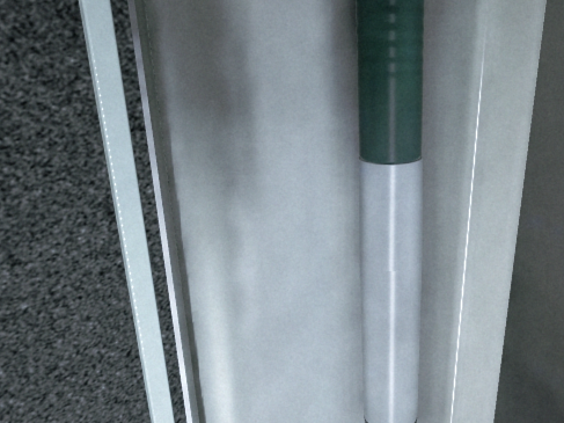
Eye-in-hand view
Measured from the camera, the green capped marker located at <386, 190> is 0.14 meters away.
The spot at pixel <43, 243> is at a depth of 0.76 meters.
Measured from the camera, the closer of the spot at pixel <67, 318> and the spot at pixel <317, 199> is the spot at pixel <317, 199>.
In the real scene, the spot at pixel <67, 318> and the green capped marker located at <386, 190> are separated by 0.76 meters, point to point.
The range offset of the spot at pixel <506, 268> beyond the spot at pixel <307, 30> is 0.02 meters.
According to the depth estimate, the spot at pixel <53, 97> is 0.72 meters from the camera.
